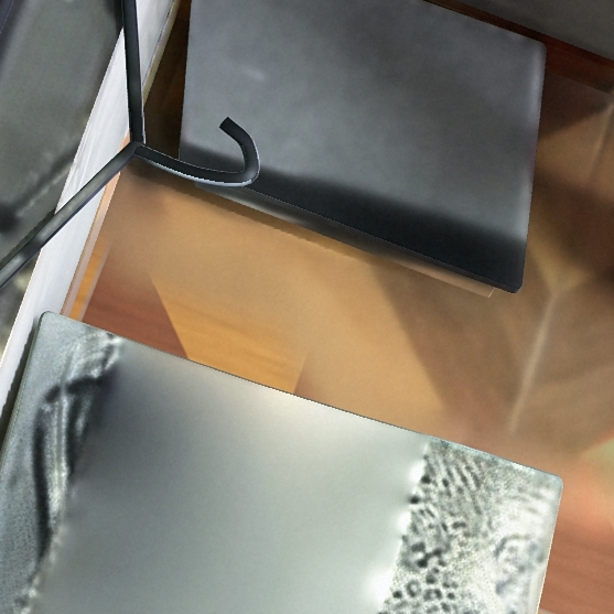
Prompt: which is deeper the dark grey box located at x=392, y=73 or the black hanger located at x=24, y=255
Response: dark grey box

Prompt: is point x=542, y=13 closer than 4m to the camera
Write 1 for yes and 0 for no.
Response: 1

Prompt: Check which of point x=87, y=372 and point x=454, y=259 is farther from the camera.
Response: point x=454, y=259

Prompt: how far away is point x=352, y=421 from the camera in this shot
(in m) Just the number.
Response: 1.74

